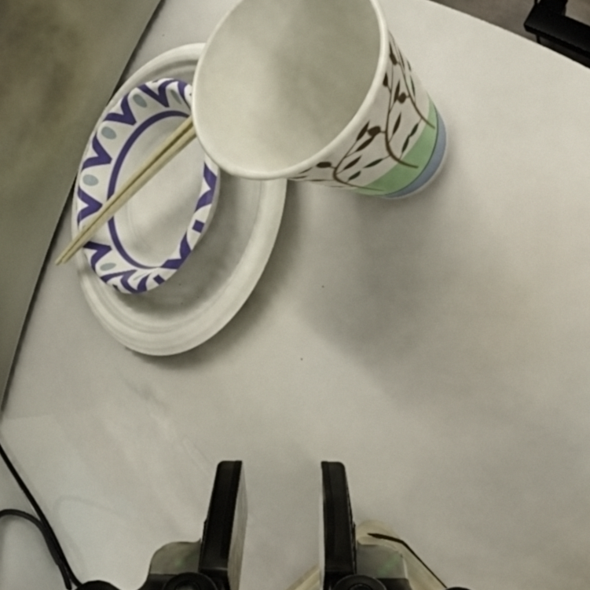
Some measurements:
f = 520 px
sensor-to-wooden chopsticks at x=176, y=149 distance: 12.0 inches
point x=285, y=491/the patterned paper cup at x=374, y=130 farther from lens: Point x=285, y=491
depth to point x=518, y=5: 40.1 inches
